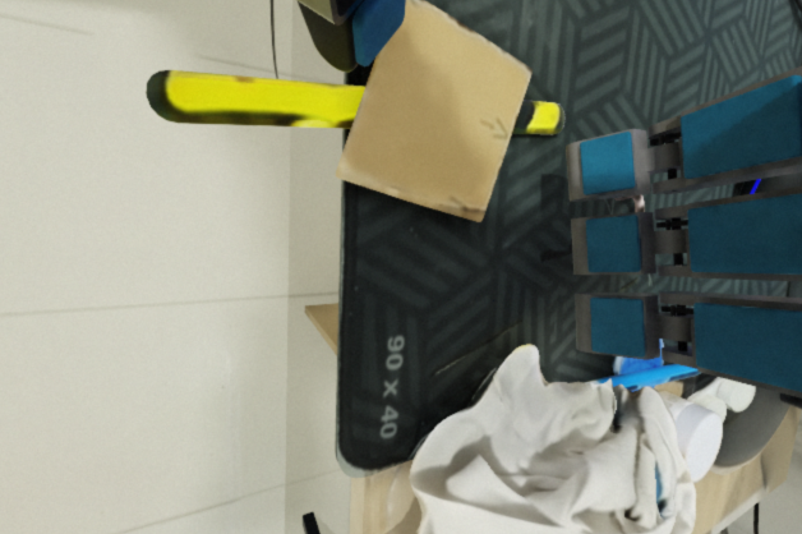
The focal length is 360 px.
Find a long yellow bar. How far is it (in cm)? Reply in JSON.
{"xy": [287, 97], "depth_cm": 12.4}
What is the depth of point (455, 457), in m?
0.17
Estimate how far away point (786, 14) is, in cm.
28.7
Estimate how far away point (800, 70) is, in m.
0.10
